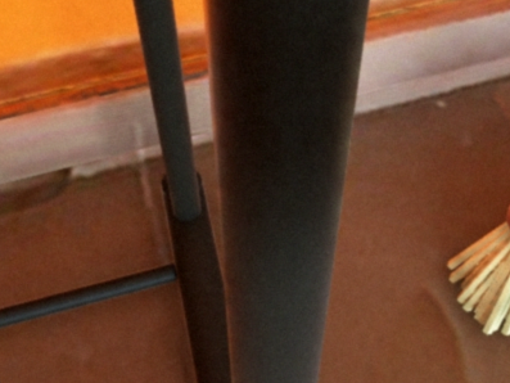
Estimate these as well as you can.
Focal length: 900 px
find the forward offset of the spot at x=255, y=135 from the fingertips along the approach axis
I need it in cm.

3.6 centimetres

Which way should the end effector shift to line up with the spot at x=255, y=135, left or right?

left

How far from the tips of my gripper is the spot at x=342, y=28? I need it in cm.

4.3 centimetres

